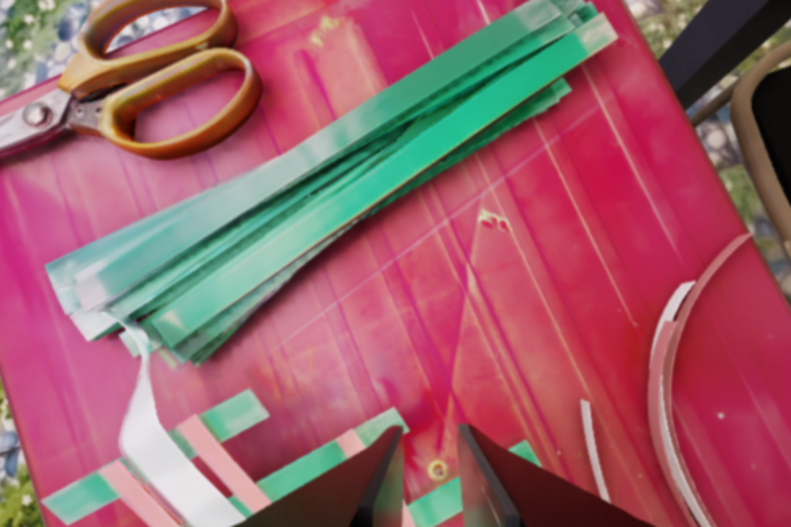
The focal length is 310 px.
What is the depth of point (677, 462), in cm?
15.8
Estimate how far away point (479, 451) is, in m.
0.089
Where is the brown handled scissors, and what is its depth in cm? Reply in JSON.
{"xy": [110, 18], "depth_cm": 18.9}
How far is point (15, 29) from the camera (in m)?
0.772
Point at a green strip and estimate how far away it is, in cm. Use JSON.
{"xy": [488, 70], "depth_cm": 17.0}
